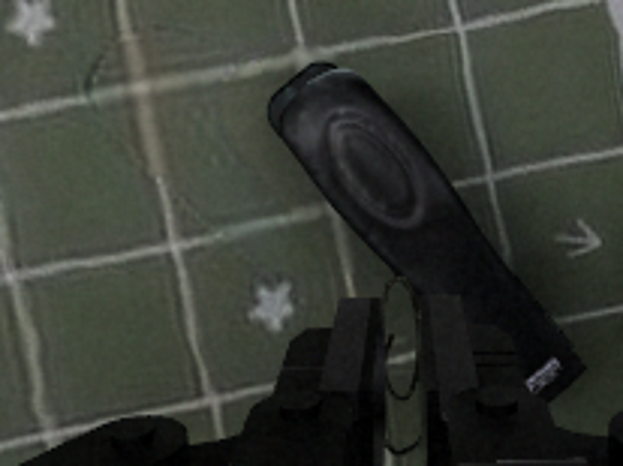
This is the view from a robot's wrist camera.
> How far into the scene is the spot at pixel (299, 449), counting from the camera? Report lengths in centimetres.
The camera is 10.9 centimetres from the spot at pixel (299, 449).
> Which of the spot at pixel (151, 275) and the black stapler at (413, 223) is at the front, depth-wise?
The black stapler at (413, 223) is closer to the camera.
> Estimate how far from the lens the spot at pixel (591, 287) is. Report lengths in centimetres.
31.7 centimetres.
